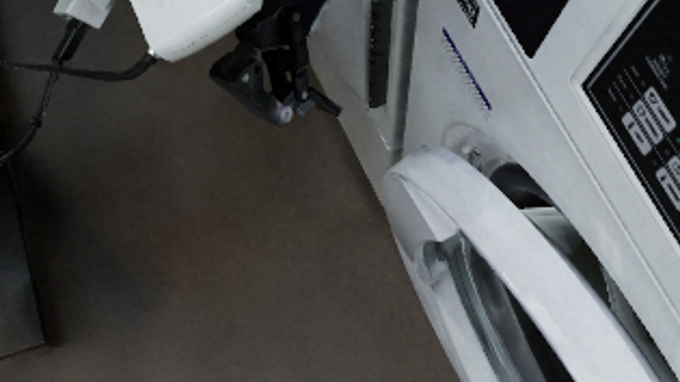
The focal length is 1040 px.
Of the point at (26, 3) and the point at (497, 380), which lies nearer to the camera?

The point at (497, 380).

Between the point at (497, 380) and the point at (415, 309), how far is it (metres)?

0.41 meters.

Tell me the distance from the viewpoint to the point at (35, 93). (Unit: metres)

1.59 meters.

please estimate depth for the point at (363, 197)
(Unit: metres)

1.53 meters.

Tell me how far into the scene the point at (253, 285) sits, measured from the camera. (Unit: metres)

1.50 meters.

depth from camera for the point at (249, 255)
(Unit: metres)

1.51 meters.

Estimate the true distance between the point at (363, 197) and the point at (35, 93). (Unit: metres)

0.51 meters.

